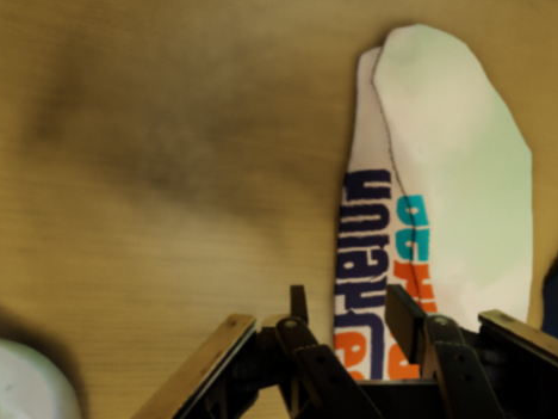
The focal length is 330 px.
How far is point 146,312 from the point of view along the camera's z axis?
0.211 meters

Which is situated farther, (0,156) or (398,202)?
(398,202)

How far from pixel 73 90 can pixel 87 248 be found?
3.45 inches

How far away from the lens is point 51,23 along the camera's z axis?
0.181m

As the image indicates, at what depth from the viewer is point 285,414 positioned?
0.792 ft

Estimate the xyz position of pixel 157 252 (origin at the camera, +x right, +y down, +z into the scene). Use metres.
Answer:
(-0.075, 0.028, 0.207)

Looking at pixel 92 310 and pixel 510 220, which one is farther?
pixel 510 220

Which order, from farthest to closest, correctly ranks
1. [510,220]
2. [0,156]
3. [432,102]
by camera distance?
[510,220] > [432,102] > [0,156]

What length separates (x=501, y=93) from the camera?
0.765 feet

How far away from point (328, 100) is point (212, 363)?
0.172 meters

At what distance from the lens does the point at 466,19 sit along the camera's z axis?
220 mm

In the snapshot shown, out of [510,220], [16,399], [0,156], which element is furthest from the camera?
[510,220]

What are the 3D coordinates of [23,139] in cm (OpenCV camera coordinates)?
(-13.5, -3.6, 18.6)

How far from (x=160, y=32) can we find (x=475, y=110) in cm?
19.8

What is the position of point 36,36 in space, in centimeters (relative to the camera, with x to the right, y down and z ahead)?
(-12.2, -8.6, 18.1)

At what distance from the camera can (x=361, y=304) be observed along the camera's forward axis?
0.229 metres

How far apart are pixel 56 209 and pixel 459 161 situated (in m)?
0.253

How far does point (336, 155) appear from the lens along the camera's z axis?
0.218m

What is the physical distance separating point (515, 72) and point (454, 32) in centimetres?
5.7

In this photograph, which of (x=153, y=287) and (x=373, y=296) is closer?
(x=153, y=287)

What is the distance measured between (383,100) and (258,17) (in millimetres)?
88

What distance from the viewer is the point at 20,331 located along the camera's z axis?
19.9 centimetres

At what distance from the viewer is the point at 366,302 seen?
0.230 m
